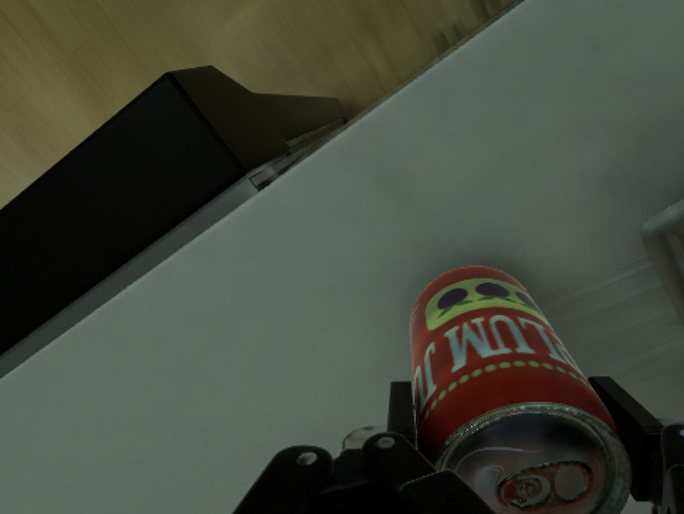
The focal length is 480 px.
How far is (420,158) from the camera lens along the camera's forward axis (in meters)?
0.21

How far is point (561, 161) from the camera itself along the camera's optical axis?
8.24 inches

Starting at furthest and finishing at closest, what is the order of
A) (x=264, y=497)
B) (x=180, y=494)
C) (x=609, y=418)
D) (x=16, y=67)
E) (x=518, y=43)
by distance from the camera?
(x=16, y=67) → (x=180, y=494) → (x=518, y=43) → (x=609, y=418) → (x=264, y=497)

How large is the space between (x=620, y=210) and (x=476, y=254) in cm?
7.0

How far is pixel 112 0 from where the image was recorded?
1.03 m

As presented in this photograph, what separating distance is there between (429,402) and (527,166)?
12.8 cm

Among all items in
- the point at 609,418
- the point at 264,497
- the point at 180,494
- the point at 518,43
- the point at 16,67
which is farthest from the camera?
the point at 16,67

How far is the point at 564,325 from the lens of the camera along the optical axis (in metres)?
0.23

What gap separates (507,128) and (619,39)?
5.5 cm

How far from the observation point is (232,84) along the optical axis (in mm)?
319

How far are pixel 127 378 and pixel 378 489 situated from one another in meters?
0.20

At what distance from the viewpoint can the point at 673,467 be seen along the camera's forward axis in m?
0.09

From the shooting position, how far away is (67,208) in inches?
10.15

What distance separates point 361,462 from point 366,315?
12.8cm

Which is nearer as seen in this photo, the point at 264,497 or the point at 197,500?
the point at 264,497

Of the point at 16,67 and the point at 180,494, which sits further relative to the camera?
the point at 16,67

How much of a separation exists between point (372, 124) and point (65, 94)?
1.09m

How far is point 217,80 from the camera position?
296mm

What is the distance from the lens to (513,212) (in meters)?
0.22

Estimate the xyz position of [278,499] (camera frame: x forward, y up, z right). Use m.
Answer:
(0.094, -0.049, -0.012)

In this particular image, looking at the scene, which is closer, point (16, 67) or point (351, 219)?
point (351, 219)

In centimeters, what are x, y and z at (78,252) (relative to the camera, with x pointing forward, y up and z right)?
(26.5, 0.1, -13.3)

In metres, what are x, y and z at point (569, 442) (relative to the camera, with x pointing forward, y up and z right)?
(0.113, -0.047, 0.058)
